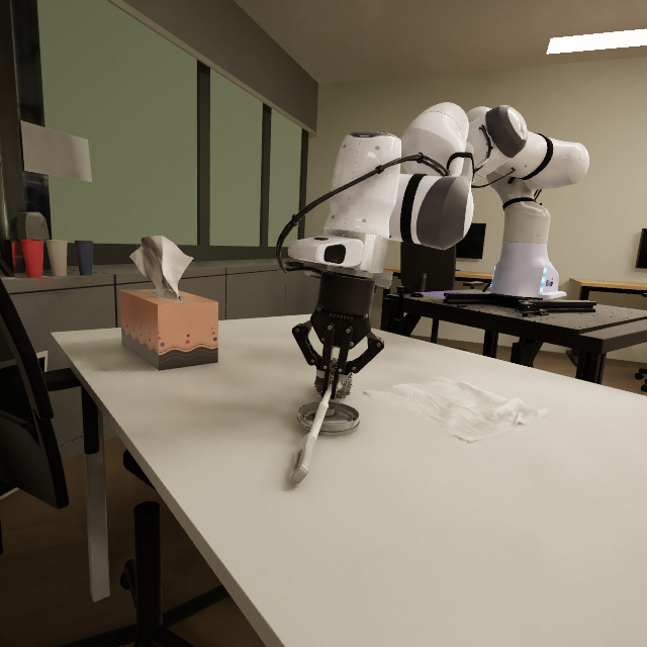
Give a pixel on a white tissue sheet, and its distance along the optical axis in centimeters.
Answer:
[506,411], 65.3 centimeters

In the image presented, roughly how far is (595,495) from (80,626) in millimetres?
1203

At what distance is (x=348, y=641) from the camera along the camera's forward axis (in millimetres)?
264

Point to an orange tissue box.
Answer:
[146, 321]

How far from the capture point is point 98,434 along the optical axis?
3.375 feet

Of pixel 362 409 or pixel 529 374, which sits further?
pixel 529 374

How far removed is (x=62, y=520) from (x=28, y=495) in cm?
22.9

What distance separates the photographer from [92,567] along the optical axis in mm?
1111

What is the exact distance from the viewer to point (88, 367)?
30.83 inches

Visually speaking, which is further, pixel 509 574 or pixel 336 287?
pixel 336 287

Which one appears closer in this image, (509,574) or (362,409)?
(509,574)

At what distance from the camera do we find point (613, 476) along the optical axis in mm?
482

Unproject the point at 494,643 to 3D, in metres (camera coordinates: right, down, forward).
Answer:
(0.105, 0.197, 0.268)

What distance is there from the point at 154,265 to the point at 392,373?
1.766 ft

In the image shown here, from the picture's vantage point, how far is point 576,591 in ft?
1.026

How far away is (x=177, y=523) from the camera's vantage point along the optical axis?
1455 mm

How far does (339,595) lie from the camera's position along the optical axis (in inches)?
11.74

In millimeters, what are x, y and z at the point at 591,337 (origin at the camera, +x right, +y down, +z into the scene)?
(565, 29, 916)

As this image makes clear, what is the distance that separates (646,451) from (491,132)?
0.605 m
